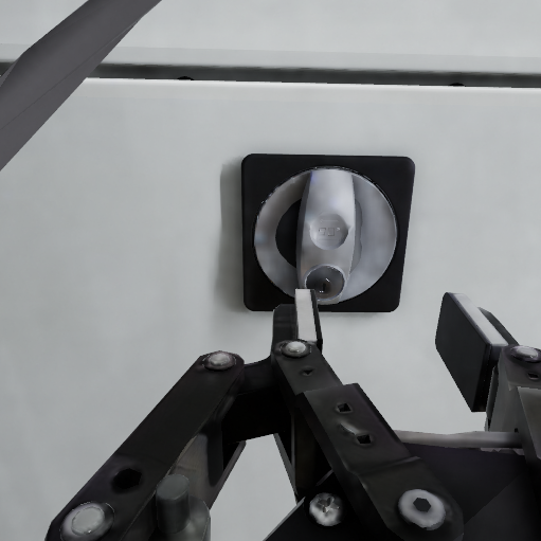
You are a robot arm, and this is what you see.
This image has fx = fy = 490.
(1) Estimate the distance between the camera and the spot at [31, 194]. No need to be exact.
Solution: About 0.25m
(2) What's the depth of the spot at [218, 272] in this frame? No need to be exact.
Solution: About 0.27m
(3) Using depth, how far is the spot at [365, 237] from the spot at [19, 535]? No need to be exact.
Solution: About 0.31m
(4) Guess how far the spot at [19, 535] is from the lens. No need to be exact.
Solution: About 0.34m
